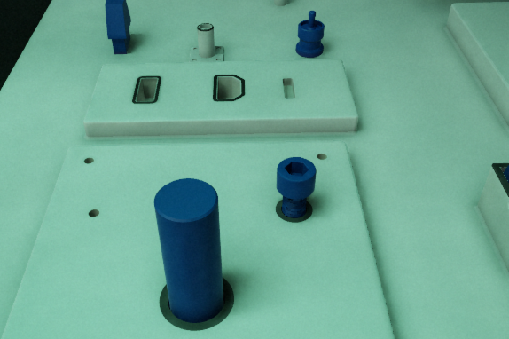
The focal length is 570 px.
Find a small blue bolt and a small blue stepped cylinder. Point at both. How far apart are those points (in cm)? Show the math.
Small blue bolt: at (295, 177), depth ≈ 18.1 cm
Small blue stepped cylinder: at (313, 36), depth ≈ 28.5 cm
Offset in the image plane ≈ 7.5 cm
Depth offset = 28.5 - 18.1 = 10.4 cm
Distance = sqrt(offset in the image plane^2 + depth offset^2) = sqrt(7.5^2 + 10.4^2) = 12.8 cm
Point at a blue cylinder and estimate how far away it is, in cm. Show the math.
Location: (198, 264)
Opposite edges: (161, 252), (220, 249)
Size in the image = sqrt((220 - 161)^2 + (252 - 249)^2) = 59 px
Actual size ≈ 1.6 cm
Depth = focal length * actual size / size in the image = 570 * 1.6 / 59 = 15.5 cm
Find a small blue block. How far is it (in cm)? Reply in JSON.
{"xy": [120, 37], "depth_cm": 29.4}
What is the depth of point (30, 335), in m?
0.161
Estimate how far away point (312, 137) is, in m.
0.242
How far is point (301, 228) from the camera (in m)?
0.189
